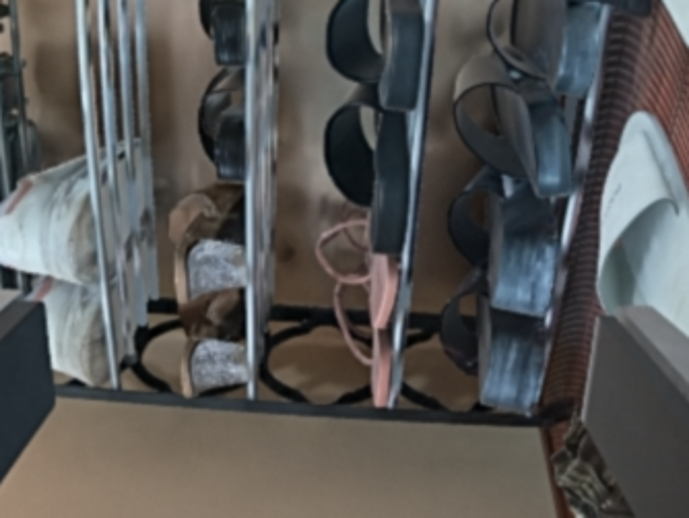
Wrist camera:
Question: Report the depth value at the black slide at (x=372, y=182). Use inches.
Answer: The depth is 32.0 inches.

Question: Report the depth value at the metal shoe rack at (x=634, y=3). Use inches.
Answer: The depth is 23.3 inches.

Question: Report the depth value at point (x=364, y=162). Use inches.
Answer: The depth is 33.1 inches.

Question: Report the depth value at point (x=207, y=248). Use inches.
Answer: The depth is 28.4 inches.

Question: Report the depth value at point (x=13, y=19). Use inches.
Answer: The depth is 31.1 inches.

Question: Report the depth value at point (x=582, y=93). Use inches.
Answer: The depth is 24.7 inches.

